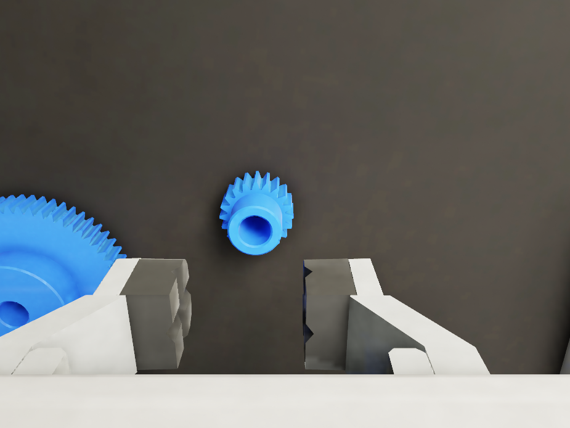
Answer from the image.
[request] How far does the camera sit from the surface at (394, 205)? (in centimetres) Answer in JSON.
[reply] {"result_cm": 15.7}
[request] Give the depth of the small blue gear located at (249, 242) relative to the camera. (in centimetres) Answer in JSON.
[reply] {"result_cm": 14.1}
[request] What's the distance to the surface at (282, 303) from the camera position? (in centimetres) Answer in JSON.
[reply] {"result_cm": 17.1}
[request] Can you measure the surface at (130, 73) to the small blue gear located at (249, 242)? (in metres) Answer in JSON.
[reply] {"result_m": 0.059}
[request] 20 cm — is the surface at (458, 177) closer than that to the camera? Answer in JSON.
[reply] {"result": true}
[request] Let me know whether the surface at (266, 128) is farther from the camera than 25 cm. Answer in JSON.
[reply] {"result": false}
